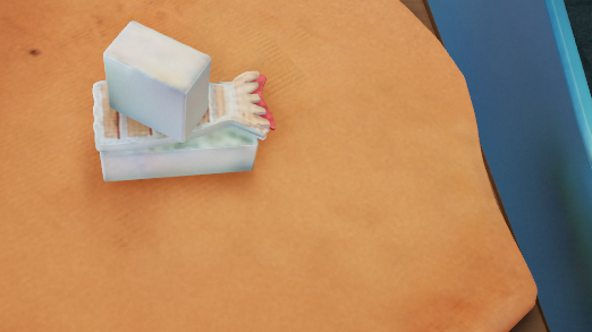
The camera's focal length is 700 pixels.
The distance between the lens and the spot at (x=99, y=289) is 0.28 m.
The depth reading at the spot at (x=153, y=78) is 0.26 m.
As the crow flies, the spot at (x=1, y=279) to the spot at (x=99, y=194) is 0.05 m.
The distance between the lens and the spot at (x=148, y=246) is 0.29 m.
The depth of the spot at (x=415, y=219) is 0.32 m.
